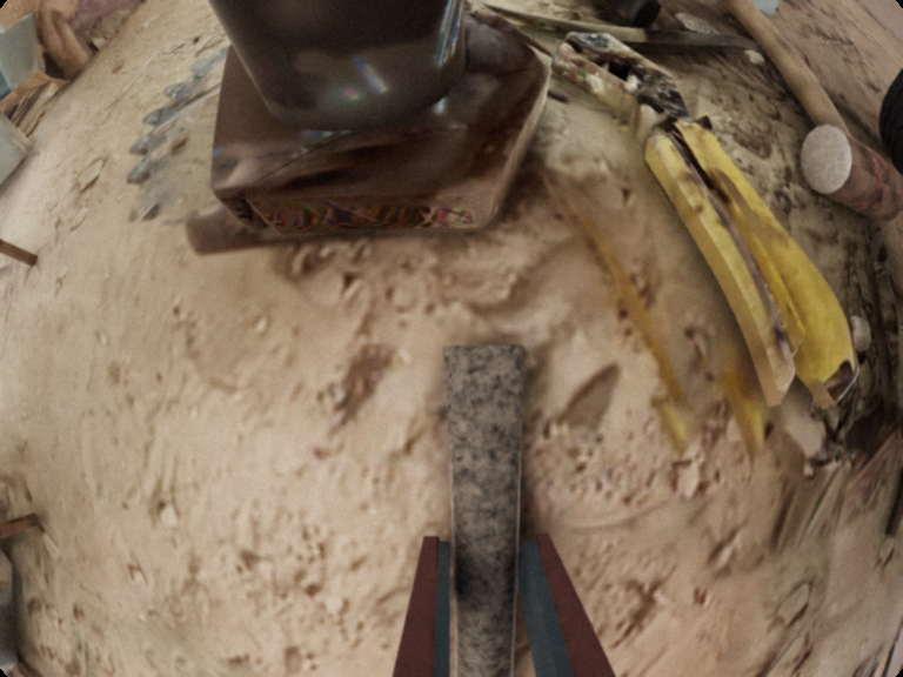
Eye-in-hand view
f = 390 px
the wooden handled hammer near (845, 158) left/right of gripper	right
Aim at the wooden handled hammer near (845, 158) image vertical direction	up
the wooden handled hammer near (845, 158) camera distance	11.5 cm
